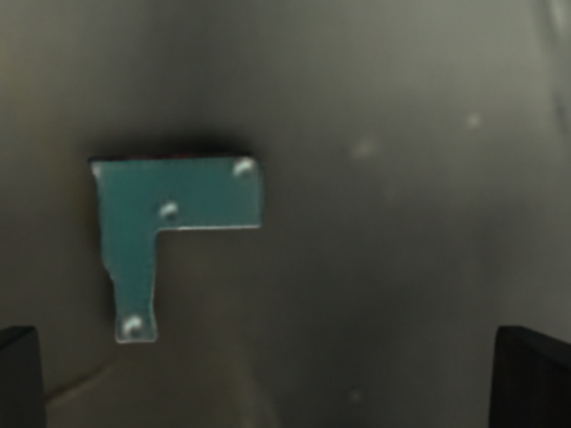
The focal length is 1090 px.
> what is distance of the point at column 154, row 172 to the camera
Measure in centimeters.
approx. 15.3 centimeters
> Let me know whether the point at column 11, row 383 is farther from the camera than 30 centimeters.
no
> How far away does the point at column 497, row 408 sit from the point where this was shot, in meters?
approx. 0.116 meters
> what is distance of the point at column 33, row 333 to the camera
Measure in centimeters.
approx. 11.4 centimeters
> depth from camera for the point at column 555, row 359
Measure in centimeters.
approx. 9.4 centimeters
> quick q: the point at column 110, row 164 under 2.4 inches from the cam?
no
